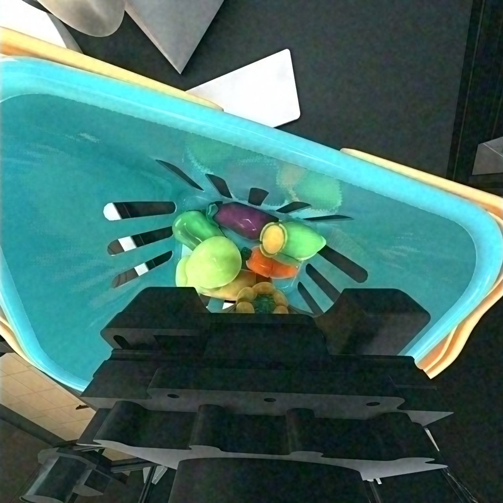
How far forward must the end effector still travel before its fingertips draw level with the toy corn cob seen at (302, 234)? approx. 1.6 cm
How do I reposition the tool tip sideways and up or down so it's aimed at the toy corn cob seen at (302, 234)? 3.6 cm right and 7.7 cm up
To get the tool pointing straight at the purple toy eggplant seen at (238, 221), which way do I go and by how much? 2.4 cm left and 8.2 cm up
I want to know how far the purple toy eggplant seen at (238, 221) is from the camera. approx. 14.4 cm
